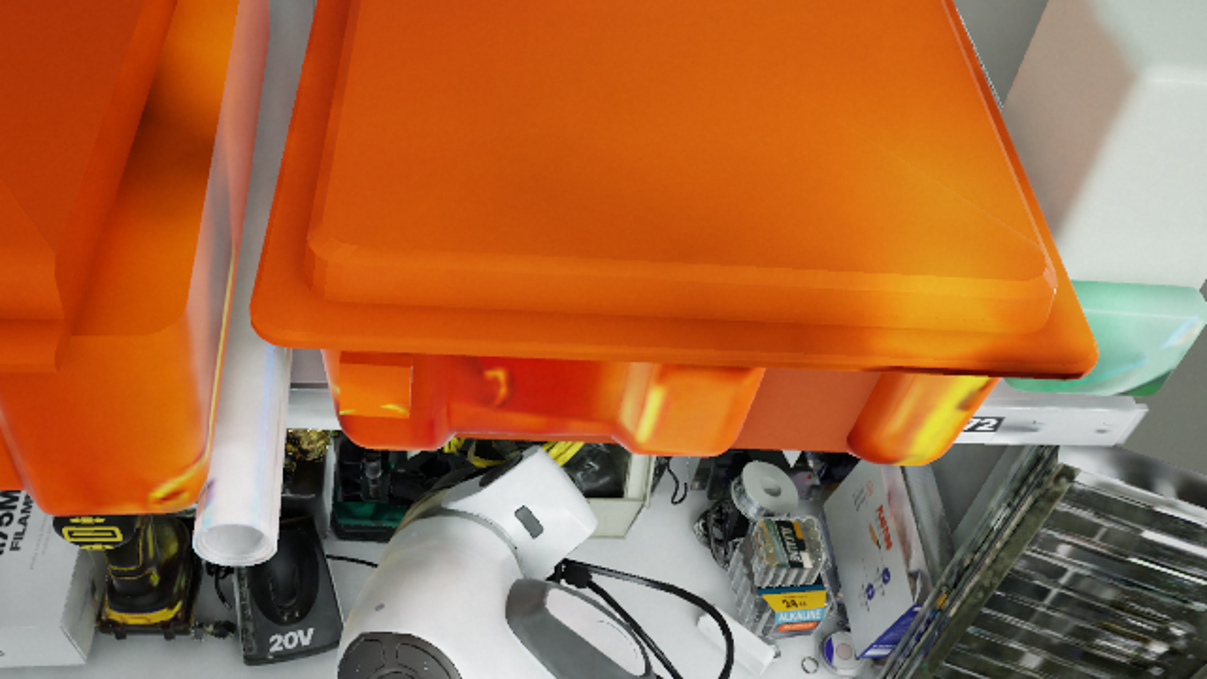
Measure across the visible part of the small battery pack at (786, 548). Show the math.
Real size ≈ 6.0 cm
Opposite edges: (784, 516), (789, 584)
Size in the image = √((789 − 784)² + (584 − 516)²) = 68 px
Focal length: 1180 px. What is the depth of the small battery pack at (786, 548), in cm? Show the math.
Distance = focal length × real size ÷ size in the image = 1180 × 6.0 ÷ 68 = 104.1 cm
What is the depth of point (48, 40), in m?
0.514
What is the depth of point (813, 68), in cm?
61.5
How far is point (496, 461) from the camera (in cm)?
102.7
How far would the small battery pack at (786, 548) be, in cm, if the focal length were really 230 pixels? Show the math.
Distance = focal length × real size ÷ size in the image = 230 × 6.0 ÷ 68 = 20.3 cm
